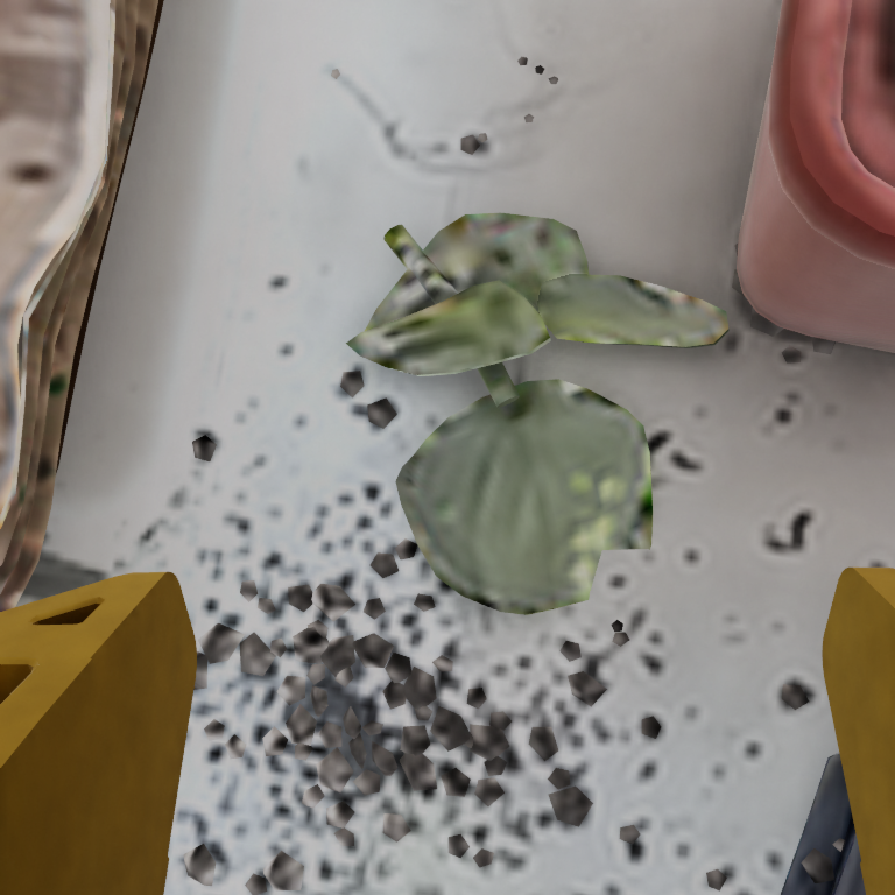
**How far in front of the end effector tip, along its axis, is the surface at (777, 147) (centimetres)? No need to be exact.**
2cm

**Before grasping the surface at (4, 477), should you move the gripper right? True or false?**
False

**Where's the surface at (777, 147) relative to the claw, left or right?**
Right

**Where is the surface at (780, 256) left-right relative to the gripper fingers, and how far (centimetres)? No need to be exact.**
4cm right

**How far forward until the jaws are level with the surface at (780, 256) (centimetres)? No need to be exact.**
6cm

